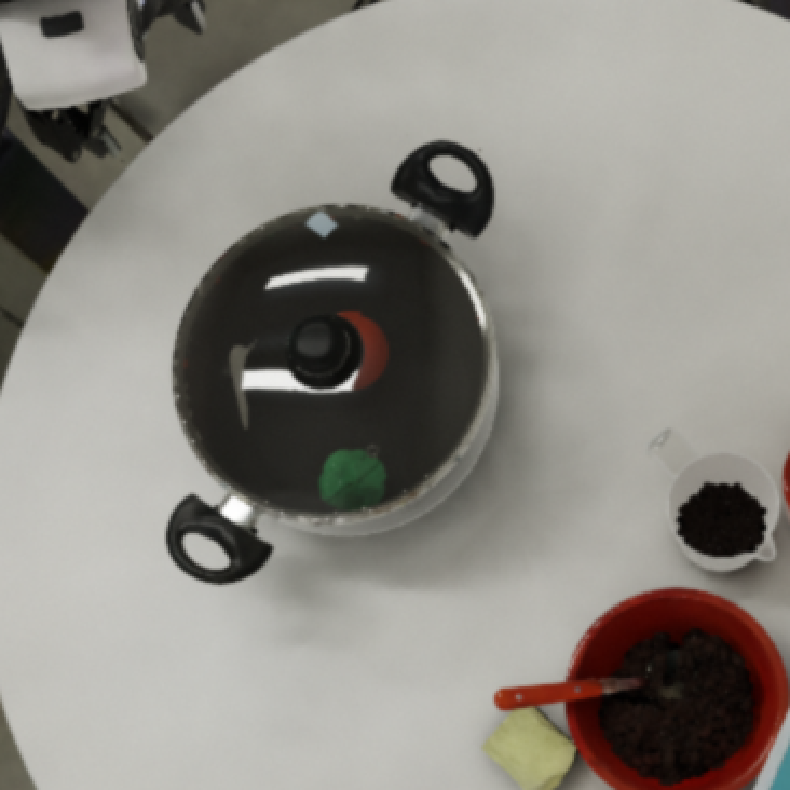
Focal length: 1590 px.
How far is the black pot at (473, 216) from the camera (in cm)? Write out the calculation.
Physical span ~ 8.2 cm
Edges: (403, 159), (490, 217)
Span in the image = sqrt((490 - 403)**2 + (217 - 159)**2) = 105 px
Depth = focal length * physical span / span in the image = 1590 * 8.2 / 105 = 124.2 cm
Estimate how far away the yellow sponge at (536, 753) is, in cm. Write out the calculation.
Physical span ~ 6.3 cm
Edges: (503, 722), (562, 778)
Span in the image = sqrt((562 - 503)**2 + (778 - 722)**2) = 81 px
Depth = focal length * physical span / span in the image = 1590 * 6.3 / 81 = 123.7 cm
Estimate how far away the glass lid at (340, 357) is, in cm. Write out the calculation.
Physical span ~ 24.6 cm
Edges: (218, 481), (450, 248)
Span in the image = sqrt((450 - 218)**2 + (481 - 248)**2) = 329 px
Depth = focal length * physical span / span in the image = 1590 * 24.6 / 329 = 118.9 cm
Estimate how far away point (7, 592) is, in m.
1.350
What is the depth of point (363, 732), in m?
1.274
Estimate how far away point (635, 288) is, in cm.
128.8
